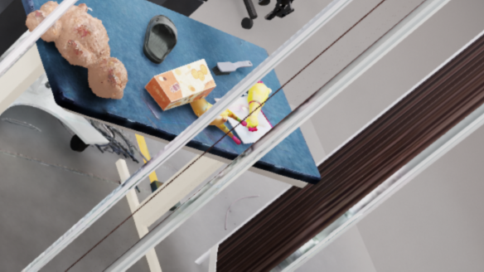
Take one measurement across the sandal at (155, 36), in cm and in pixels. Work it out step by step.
Real size ~ 10.8 cm
Opposite edges: (145, 29), (172, 49)
Size in the image = sqrt((172 - 145)**2 + (49 - 29)**2) = 34 px
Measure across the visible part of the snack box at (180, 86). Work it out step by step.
Real size ~ 11.6 cm
Opposite edges: (174, 68), (186, 103)
Size in the image = sqrt((186 - 174)**2 + (103 - 68)**2) = 37 px
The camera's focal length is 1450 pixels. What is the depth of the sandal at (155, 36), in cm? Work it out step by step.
Depth = focal length * real size / size in the image = 1450 * 10.8 / 34 = 460.6 cm
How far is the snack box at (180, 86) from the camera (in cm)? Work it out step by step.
Depth = focal length * real size / size in the image = 1450 * 11.6 / 37 = 454.6 cm
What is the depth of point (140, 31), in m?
4.663
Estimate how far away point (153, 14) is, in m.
4.800
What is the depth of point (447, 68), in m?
4.824
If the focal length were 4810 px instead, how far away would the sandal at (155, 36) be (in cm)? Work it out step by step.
Depth = focal length * real size / size in the image = 4810 * 10.8 / 34 = 1527.9 cm
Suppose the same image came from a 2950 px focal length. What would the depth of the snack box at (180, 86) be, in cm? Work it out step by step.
Depth = focal length * real size / size in the image = 2950 * 11.6 / 37 = 924.9 cm
